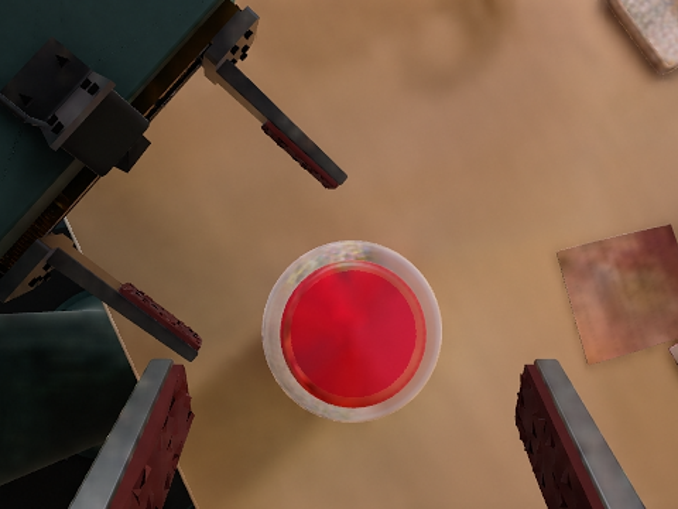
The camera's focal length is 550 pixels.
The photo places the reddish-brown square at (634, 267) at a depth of 0.332 m.
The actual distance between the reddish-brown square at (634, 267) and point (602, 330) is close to 0.043 m.
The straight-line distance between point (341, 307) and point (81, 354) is 0.495 m.
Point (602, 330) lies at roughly 0.328 m from the camera.
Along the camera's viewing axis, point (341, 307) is 0.146 m out.
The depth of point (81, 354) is 0.558 m.
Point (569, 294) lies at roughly 0.330 m from the camera.
